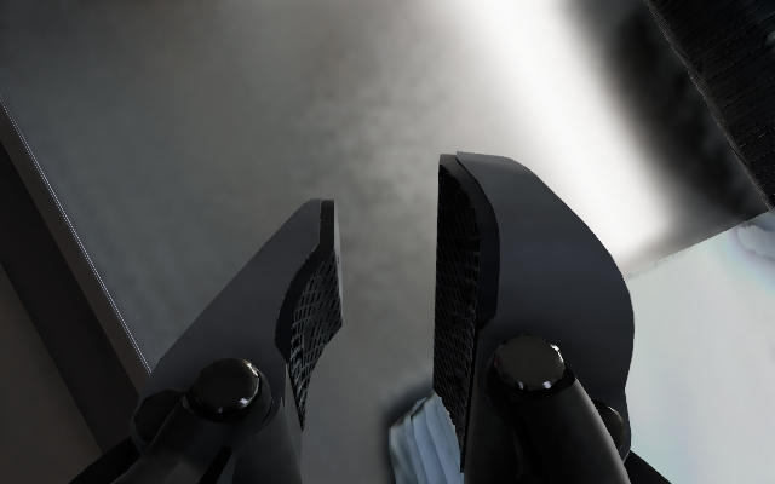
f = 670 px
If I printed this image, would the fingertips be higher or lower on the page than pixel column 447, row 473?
higher
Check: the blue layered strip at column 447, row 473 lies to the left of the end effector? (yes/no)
no
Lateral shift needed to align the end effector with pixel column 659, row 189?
right by 0.156 m
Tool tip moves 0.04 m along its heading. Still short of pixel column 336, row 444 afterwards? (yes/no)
no
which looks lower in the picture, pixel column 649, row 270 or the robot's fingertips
pixel column 649, row 270
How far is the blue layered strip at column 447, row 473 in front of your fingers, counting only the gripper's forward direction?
0.013 m
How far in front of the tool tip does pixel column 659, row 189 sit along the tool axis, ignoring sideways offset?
0.209 m
